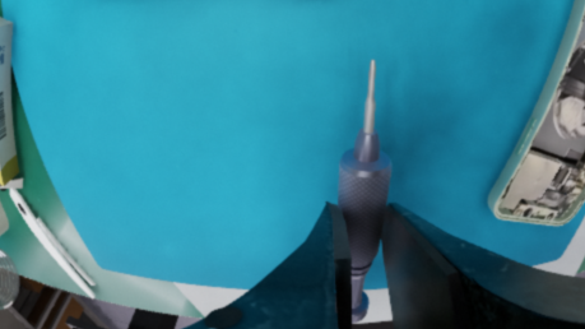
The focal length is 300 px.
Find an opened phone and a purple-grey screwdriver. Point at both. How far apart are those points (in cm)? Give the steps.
Opened phone: pixel (551, 174), depth ~ 11.8 cm
Purple-grey screwdriver: pixel (360, 182), depth ~ 8.5 cm
Offset across the image ~ 10.0 cm
Depth offset = 11.8 - 8.5 = 3.3 cm
Straight-line distance = sqrt(offset across the image**2 + depth offset**2) = sqrt(10.0**2 + 3.3**2) = 10.5 cm
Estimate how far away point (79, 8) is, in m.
0.085
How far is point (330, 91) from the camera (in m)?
0.105
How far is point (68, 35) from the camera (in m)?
0.090
